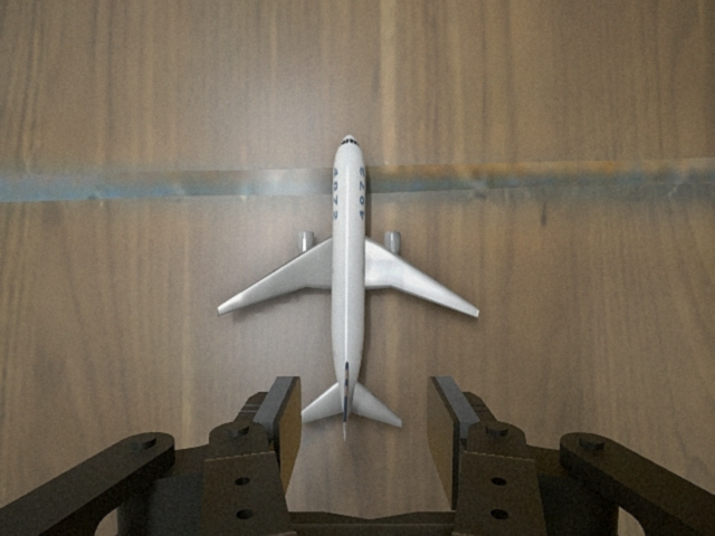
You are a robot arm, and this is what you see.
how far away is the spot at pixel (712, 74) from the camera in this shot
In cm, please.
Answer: 26.7 cm
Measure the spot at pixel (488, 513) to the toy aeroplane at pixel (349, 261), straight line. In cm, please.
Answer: 17.3 cm
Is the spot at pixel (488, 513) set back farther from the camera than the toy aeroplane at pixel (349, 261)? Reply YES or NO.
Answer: NO
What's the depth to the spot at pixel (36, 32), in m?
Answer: 0.271 m
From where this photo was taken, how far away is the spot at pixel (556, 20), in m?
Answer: 0.270 m
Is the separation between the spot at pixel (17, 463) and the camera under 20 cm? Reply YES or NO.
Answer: NO
